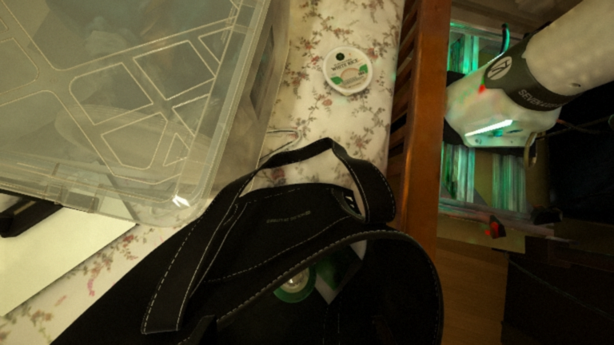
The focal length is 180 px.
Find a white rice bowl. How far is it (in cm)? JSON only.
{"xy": [349, 73], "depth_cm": 48.0}
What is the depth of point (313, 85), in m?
0.504
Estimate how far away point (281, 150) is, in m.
0.475
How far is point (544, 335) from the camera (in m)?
1.010
